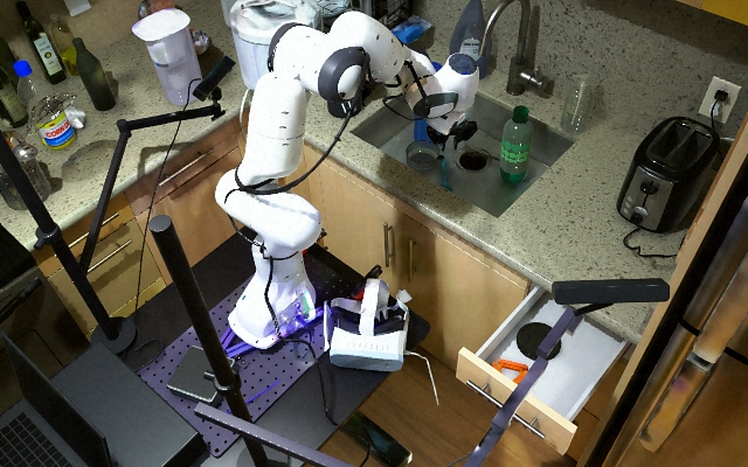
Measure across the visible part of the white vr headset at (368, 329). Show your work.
Physical size ~ 21.0 cm
Opposite edges: (364, 368), (374, 279)
Apparent size = sqrt((374 - 364)**2 + (368 - 279)**2) = 90 px
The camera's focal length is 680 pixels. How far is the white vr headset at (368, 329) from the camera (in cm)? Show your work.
Distance from the camera = focal length * physical size / apparent size = 680 * 21.0 / 90 = 158.7 cm
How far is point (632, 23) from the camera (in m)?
1.728
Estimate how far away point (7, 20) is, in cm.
200.9
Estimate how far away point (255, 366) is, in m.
1.601
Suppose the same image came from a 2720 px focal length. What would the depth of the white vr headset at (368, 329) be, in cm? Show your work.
Distance from the camera = focal length * physical size / apparent size = 2720 * 21.0 / 90 = 634.7 cm
